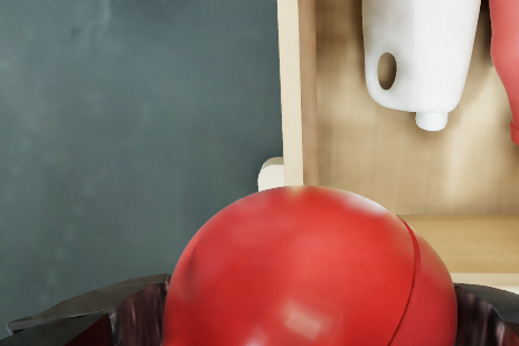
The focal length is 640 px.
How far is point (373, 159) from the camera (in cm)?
26.5
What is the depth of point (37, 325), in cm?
10.2
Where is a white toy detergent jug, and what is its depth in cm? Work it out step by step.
Position in the image: (423, 11)
Edges: (363, 30), (474, 39)
Size in pixels = sqrt((474 - 363)^2 + (39 - 30)^2) = 111 px
Real size: about 3.9 cm
Depth = focal length * real size / size in pixels = 640 * 3.9 / 111 = 22.5 cm
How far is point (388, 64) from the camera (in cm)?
25.3
